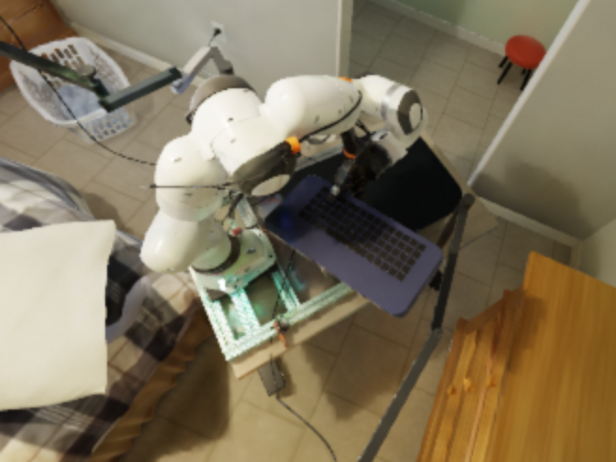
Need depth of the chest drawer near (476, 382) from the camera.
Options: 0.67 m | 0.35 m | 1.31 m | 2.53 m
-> 1.31 m
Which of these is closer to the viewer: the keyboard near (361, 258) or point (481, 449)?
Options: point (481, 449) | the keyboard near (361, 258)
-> the keyboard near (361, 258)
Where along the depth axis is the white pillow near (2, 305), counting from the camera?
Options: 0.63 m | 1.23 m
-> 1.23 m
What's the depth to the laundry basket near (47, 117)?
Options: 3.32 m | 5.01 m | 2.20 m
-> 2.20 m
